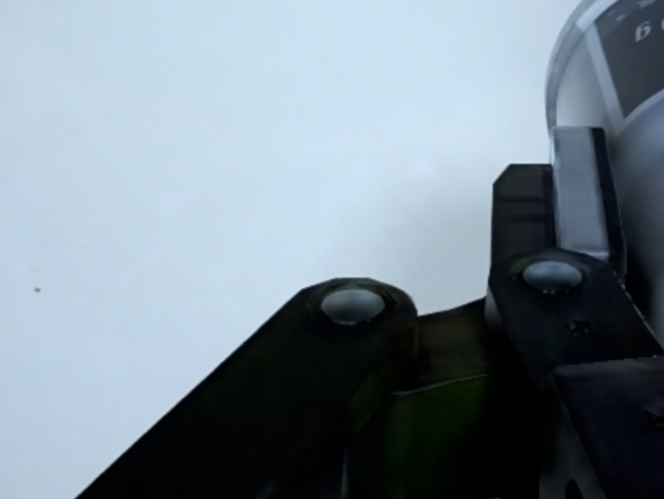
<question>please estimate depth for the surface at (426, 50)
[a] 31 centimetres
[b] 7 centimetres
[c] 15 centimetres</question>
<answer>a</answer>
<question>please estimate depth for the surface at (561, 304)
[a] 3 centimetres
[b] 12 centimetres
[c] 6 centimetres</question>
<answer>b</answer>
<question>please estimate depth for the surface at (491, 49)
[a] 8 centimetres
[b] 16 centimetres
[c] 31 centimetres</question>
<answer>c</answer>
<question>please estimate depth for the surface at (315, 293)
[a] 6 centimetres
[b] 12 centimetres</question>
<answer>b</answer>
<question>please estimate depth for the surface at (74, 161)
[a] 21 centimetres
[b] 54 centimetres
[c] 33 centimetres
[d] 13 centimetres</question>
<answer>c</answer>
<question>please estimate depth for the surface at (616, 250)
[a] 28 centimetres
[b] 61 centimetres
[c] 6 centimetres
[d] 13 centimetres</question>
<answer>d</answer>
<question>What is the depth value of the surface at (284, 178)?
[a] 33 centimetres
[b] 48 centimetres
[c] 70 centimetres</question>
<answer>a</answer>
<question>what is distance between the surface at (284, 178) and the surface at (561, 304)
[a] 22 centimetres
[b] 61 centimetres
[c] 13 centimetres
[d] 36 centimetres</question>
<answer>a</answer>
